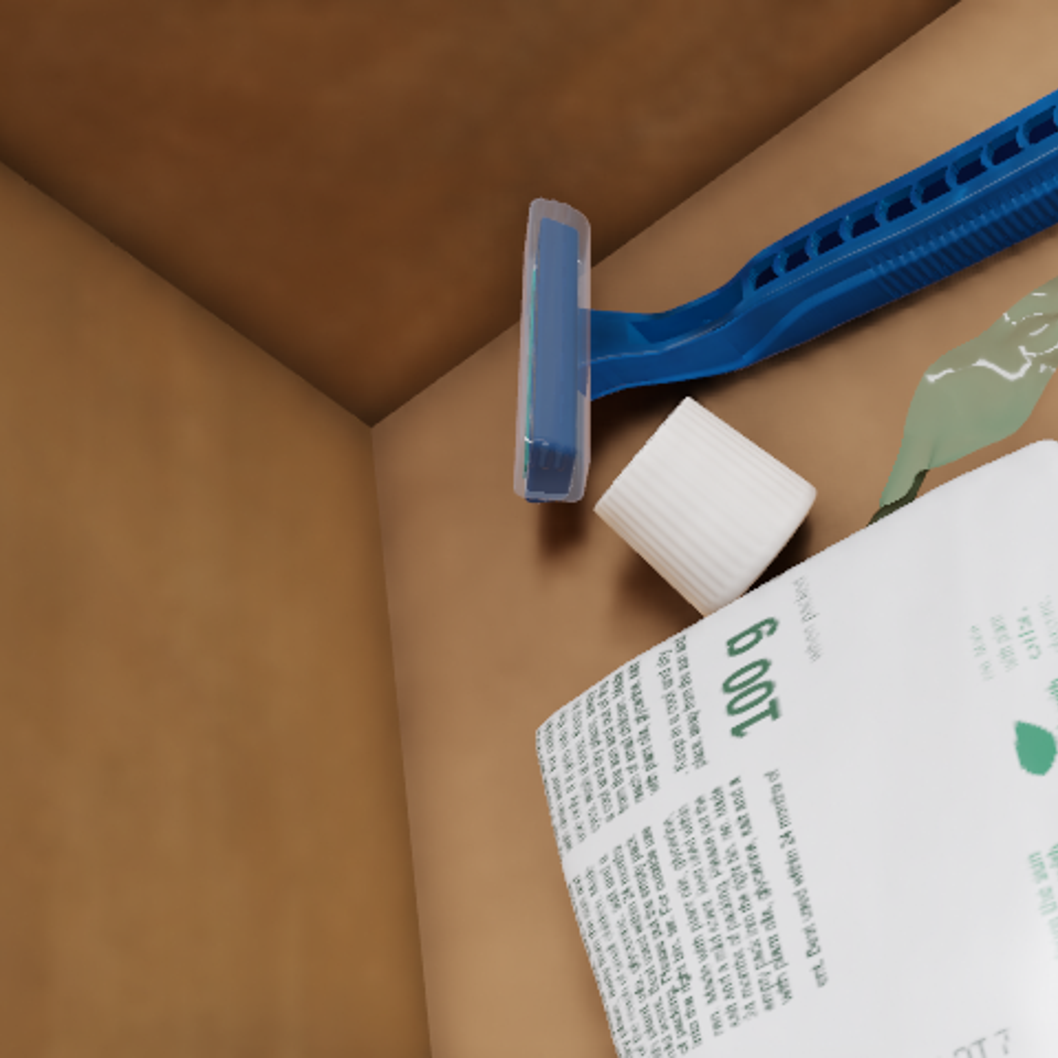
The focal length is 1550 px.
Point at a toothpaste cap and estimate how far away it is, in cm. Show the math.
Location: (699, 534)
Edge pixels: (639, 453), (771, 561)
Apparent span = sqrt((771 - 639)^2 + (561 - 453)^2) = 171 px
Real span ≈ 1.7 cm
Depth = focal length * real span / apparent span = 1550 * 1.7 / 171 = 15.4 cm
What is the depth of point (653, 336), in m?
0.188
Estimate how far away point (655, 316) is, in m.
0.187
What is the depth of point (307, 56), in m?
0.184
